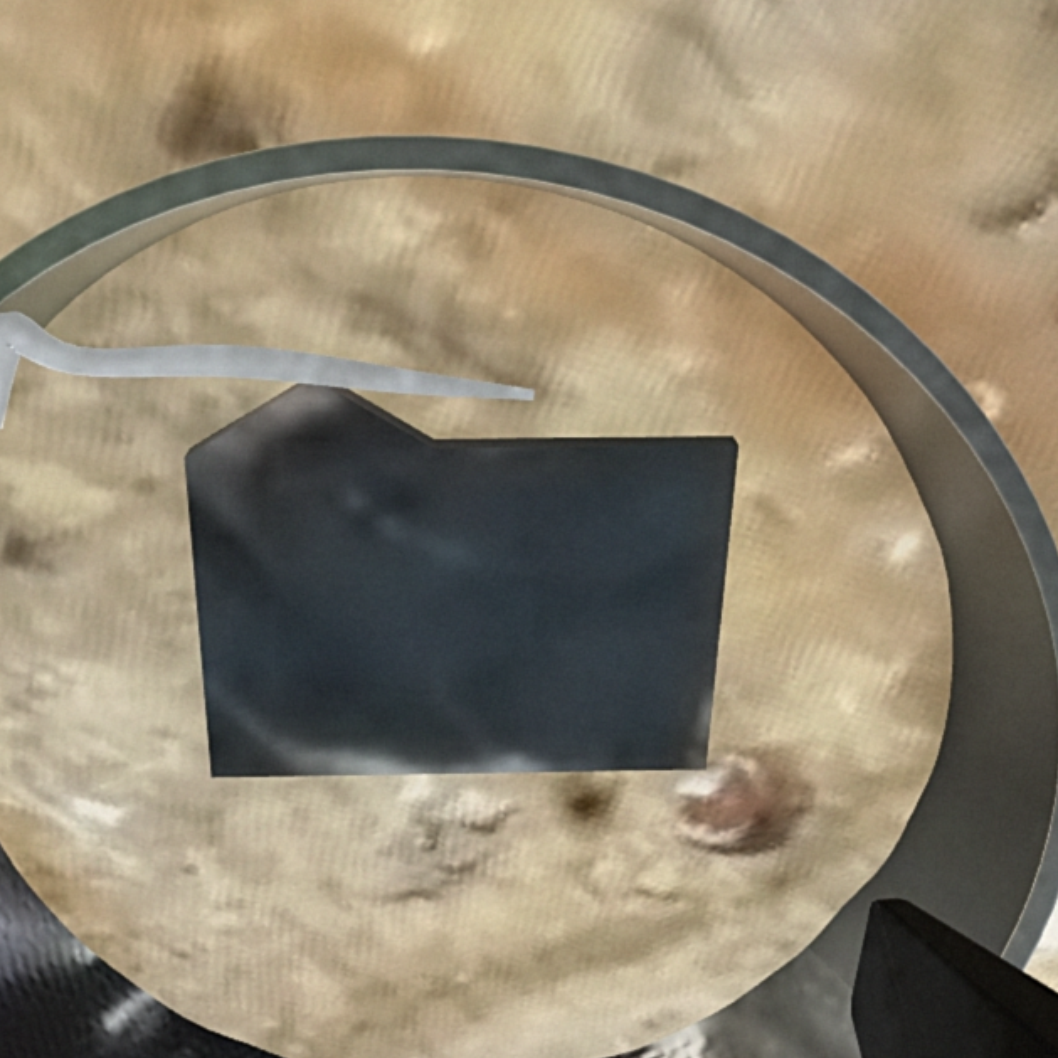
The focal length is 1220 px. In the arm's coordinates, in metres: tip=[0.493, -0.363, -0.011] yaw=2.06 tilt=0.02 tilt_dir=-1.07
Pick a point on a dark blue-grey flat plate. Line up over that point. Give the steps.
Dark blue-grey flat plate: at (360, 656)
Where the gripper would land: (421, 636)
Offset right in the picture ≈ -0.009 m
Offset up in the picture ≈ -0.003 m
Picture right, in the arm's axes = (cos(yaw), sin(yaw)) = (cos(2.06), sin(2.06)) = (-0.470, 0.883)
Picture up, in the arm's axes = (-sin(yaw), cos(yaw)) = (-0.883, -0.470)
Move = offset right · picture right + offset up · picture up = -0.009 · (-0.470, 0.883) + (-0.003) · (-0.883, -0.470) = (0.007, -0.007) m
Goal = tip + move = (0.493, -0.363) + (0.007, -0.007) = (0.500, -0.370) m
Length of the move = √(0.007² + (-0.007)²) = 0.010 m
Lined up before the move (within 0.02 m)? 0.010 < 0.02, so yes
